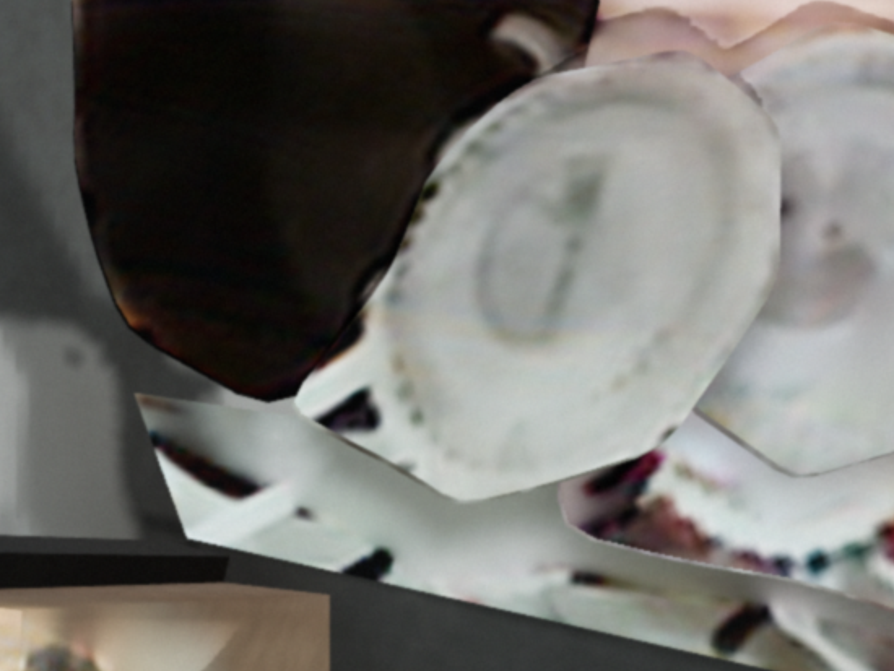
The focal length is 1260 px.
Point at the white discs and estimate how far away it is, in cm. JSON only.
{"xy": [607, 291], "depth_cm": 19.4}
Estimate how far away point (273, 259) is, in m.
0.218
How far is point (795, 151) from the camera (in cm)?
20.2
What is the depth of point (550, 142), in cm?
20.5
